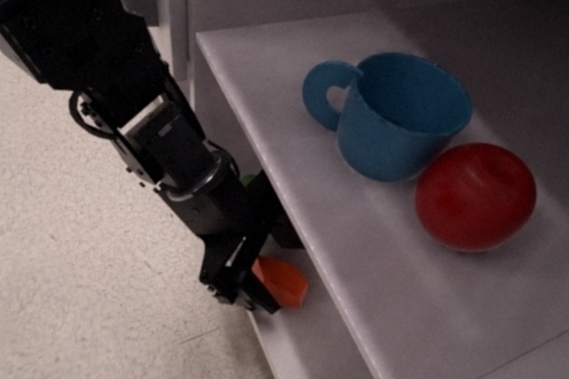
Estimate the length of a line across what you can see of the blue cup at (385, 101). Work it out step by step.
True span ≈ 5.9 cm
Opposite edges: (339, 148), (427, 59)
Span in the image = √((427 − 339)² + (148 − 59)²) = 125 px
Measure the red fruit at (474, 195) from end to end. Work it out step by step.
True span ≈ 4.4 cm
Opposite edges: (436, 157), (514, 235)
Span in the image = √((514 − 436)² + (235 − 157)²) = 110 px
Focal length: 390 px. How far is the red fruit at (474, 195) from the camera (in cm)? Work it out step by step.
Distance from the camera = focal length × true span / span in the image = 390 × 4.4 / 110 = 15.6 cm
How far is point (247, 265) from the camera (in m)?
0.27
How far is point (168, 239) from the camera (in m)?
0.46
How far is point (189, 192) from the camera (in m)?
0.23
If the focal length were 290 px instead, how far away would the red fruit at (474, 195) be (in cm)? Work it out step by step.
Distance from the camera = focal length × true span / span in the image = 290 × 4.4 / 110 = 11.6 cm
